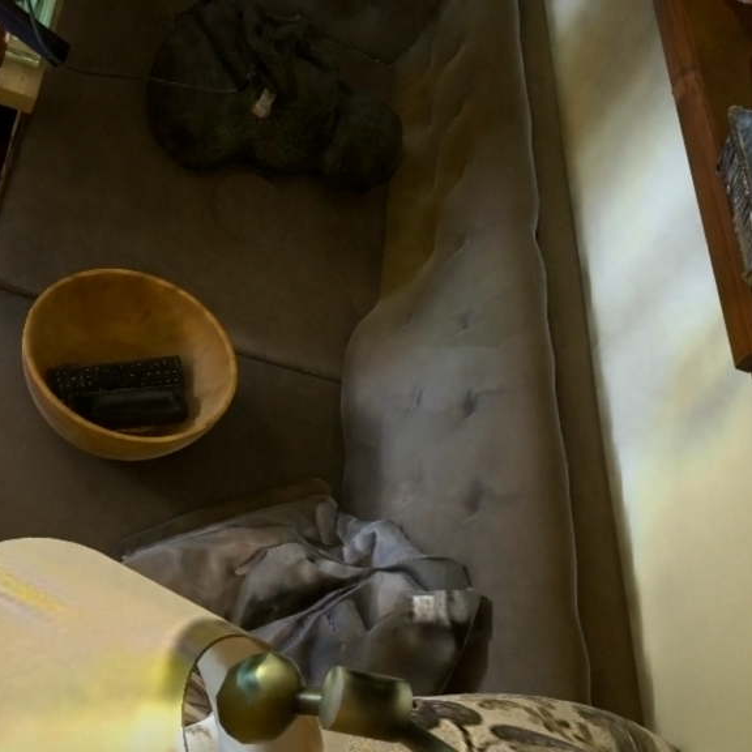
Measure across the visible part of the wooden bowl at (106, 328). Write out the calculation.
True span ≈ 28.1 cm
Opposite edges: (23, 364), (236, 364)
Apparent span = 236 − 23 = 213 px
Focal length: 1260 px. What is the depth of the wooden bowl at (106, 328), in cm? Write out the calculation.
Distance from the camera = focal length × true span / apparent span = 1260 × 28.1 / 213 = 166.2 cm
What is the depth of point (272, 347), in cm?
191.9
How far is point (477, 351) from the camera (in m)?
1.712
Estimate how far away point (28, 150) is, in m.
1.933
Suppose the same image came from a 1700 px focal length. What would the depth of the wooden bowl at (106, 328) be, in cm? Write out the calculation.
Distance from the camera = focal length × true span / apparent span = 1700 × 28.1 / 213 = 224.3 cm
